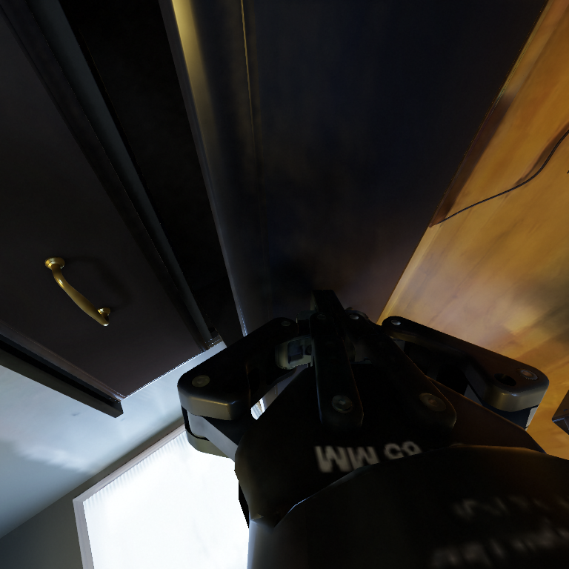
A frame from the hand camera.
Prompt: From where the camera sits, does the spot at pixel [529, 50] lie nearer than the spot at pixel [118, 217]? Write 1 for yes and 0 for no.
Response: 0

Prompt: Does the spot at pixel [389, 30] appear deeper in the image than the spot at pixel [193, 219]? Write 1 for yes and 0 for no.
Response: 0

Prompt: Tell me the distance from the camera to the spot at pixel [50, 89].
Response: 20.1 cm

